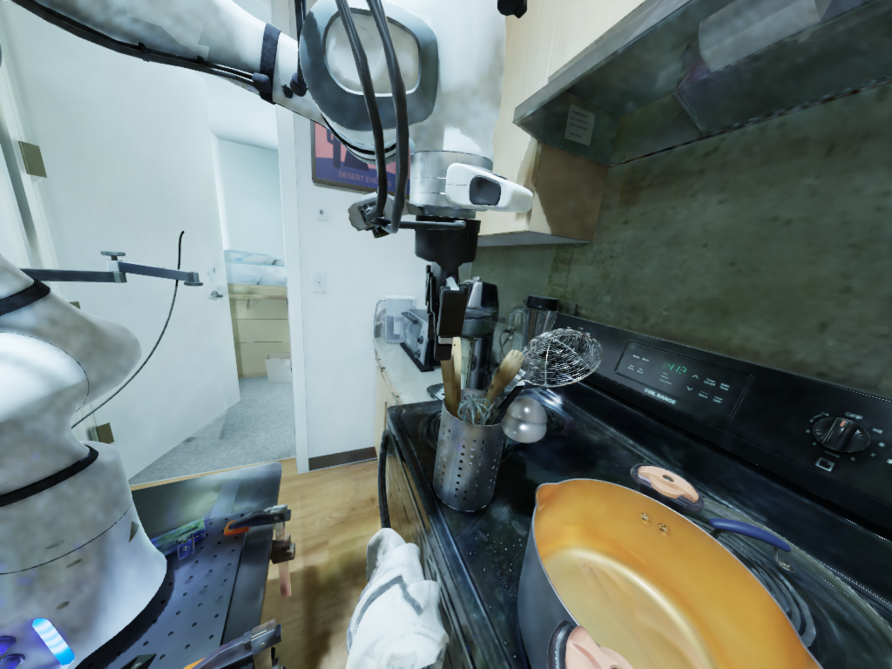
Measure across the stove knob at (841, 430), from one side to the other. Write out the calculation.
Real size ≈ 5.3 cm
Edges: (841, 418), (841, 452)
Apparent size = 452 − 418 = 34 px
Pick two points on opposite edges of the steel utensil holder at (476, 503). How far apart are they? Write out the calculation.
Real size ≈ 11.3 cm
Edges: (436, 450), (499, 463)
Apparent size = √((499 − 436)² + (463 − 450)²) = 64 px
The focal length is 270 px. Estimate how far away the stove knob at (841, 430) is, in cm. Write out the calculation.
Depth = focal length × real size / apparent size = 270 × 5.3 / 34 = 42.1 cm
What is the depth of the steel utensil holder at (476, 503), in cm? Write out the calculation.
Depth = focal length × real size / apparent size = 270 × 11.3 / 64 = 47.7 cm
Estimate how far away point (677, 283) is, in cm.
70.9
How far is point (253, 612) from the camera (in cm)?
41.9
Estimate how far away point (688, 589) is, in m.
0.335
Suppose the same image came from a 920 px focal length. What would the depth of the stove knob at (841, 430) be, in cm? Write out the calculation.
Depth = focal length × real size / apparent size = 920 × 5.3 / 34 = 143.4 cm
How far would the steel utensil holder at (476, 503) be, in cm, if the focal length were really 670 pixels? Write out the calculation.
Depth = focal length × real size / apparent size = 670 × 11.3 / 64 = 118.3 cm
